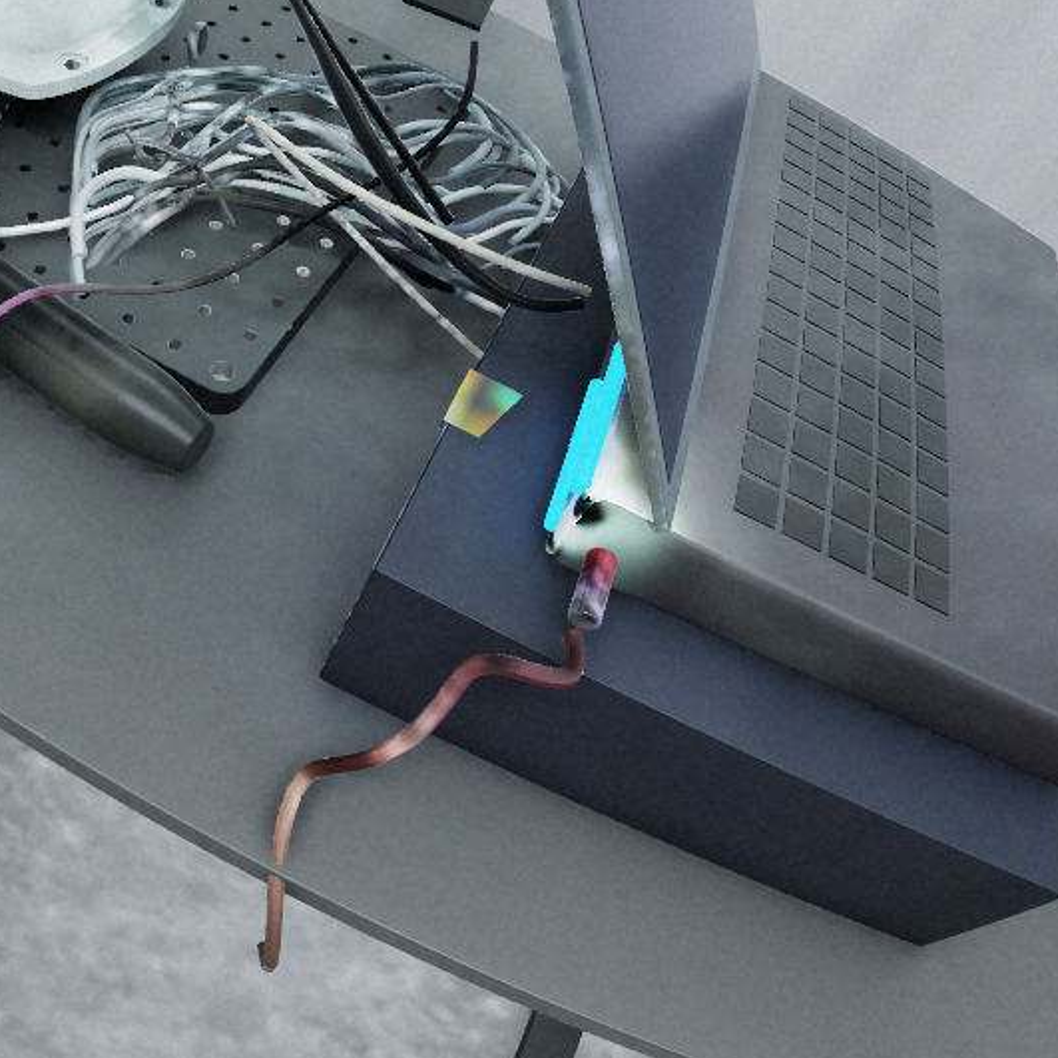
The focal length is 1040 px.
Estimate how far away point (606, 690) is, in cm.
33.3
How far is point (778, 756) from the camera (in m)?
0.337
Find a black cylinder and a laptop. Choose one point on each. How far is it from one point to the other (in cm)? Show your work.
Black cylinder: pixel (30, 333), depth ≈ 39.2 cm
Laptop: pixel (756, 365), depth ≈ 38.1 cm
Offset in the image plane ≈ 28.8 cm
Depth offset = 39.2 - 38.1 = 1.1 cm
Straight-line distance = sqrt(offset in the image plane^2 + depth offset^2) = sqrt(28.8^2 + 1.1^2) = 28.8 cm
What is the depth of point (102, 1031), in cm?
105.6
